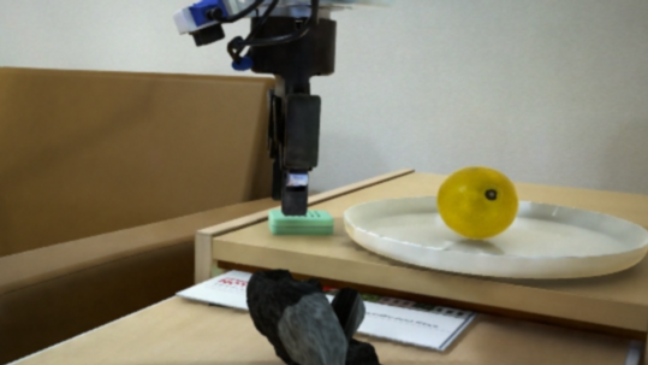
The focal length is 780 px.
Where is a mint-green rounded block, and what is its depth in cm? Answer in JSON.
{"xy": [295, 225], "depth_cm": 70.1}
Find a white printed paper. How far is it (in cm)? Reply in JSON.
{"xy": [432, 324], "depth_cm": 56.9}
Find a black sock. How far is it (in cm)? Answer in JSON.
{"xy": [334, 358], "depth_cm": 37.2}
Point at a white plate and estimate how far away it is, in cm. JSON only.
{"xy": [577, 233], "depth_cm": 72.7}
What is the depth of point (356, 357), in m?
0.47
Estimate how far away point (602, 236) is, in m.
0.71
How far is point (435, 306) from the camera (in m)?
0.61
